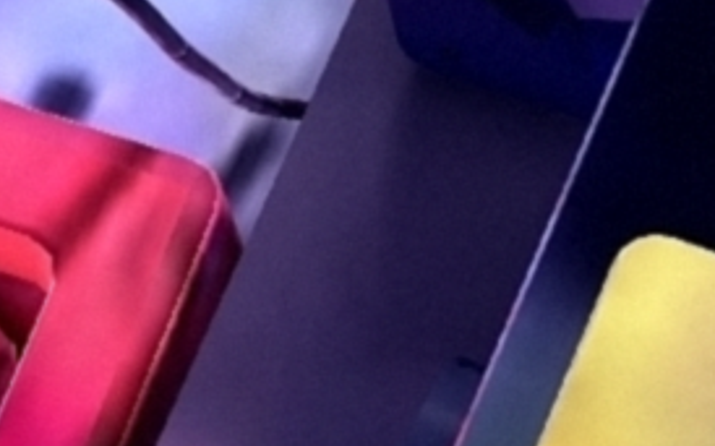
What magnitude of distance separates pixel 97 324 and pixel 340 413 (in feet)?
0.26

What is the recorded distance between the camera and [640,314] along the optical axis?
0.31m

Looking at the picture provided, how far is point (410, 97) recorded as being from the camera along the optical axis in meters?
0.45

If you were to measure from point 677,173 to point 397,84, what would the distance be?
13.5cm

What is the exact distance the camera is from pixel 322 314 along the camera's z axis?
1.453 ft

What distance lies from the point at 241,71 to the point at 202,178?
0.07 m

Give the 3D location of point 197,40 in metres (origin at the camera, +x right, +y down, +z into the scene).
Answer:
(-0.026, -0.030, 0.587)

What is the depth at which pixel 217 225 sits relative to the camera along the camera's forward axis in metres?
0.52

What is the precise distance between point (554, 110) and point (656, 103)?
12.7cm

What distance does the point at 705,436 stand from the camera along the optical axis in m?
0.30

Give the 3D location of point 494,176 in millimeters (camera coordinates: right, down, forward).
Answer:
(17, -6, 447)

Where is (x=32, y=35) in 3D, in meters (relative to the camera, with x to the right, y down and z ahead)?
(-0.053, -0.031, 0.591)

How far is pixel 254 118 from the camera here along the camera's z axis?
1.908ft

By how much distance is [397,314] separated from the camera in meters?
0.44

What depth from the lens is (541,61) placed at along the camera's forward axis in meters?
0.43

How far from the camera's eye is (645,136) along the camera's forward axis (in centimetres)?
32.2
